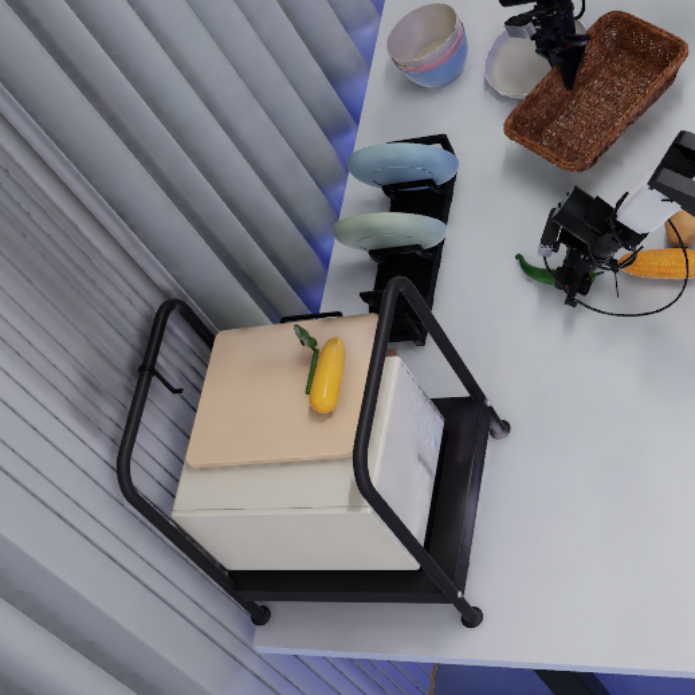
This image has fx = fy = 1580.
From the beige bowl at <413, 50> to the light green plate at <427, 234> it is 0.51 metres.
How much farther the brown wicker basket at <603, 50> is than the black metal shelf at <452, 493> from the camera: 0.37 metres.
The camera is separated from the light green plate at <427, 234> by 2.65 metres.
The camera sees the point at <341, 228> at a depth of 2.65 metres.
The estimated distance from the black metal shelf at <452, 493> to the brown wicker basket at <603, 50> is 0.85 metres.
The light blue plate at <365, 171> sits 2.74 metres from the camera.
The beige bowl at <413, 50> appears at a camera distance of 3.00 metres.
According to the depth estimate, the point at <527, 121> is 2.71 metres from the camera.
